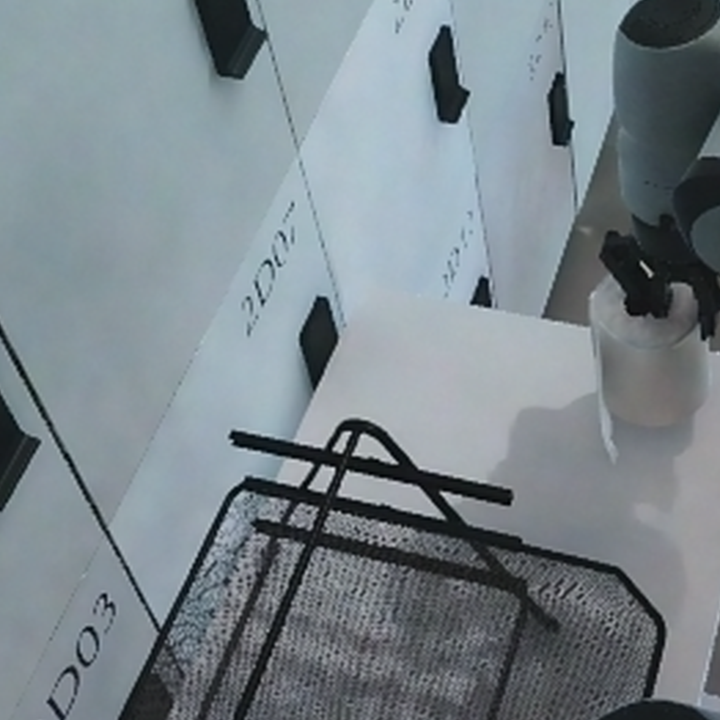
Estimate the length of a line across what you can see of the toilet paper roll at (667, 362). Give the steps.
Actual size ≈ 9.4 cm
Endpoints: (596, 371), (708, 358)
Apparent size = √((708 − 596)² + (371 − 358)²) = 113 px
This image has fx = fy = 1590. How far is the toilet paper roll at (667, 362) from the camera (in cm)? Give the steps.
Depth = focal length × actual size ÷ apparent size = 1590 × 9.4 ÷ 113 = 132.3 cm
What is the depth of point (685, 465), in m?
1.367
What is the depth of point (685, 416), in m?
1.347
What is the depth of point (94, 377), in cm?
109.2
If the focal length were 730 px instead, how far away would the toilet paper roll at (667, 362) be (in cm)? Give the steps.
Depth = focal length × actual size ÷ apparent size = 730 × 9.4 ÷ 113 = 60.7 cm
